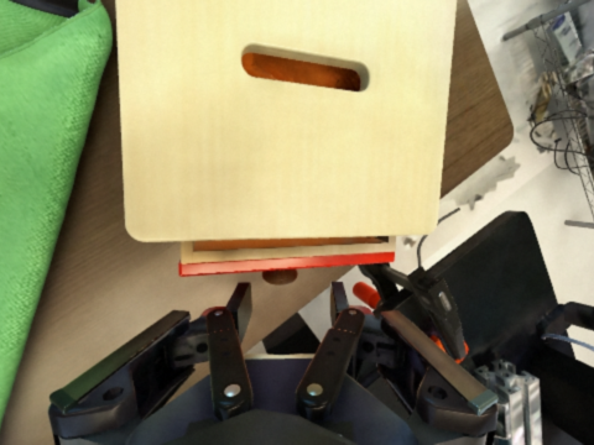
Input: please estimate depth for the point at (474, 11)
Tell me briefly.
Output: Roughly 109.7 cm.
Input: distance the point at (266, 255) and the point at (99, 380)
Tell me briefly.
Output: Straight line: 7.7 cm.
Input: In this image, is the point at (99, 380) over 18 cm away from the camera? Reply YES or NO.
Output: NO
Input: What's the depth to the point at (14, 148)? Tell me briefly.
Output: Depth: 18.9 cm.
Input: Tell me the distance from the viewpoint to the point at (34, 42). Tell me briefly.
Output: Estimated at 18.0 cm.
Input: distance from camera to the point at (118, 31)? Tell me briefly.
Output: Depth: 11.0 cm.
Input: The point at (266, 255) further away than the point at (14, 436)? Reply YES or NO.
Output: NO
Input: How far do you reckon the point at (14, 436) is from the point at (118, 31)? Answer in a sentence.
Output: It comes to 27.2 cm.
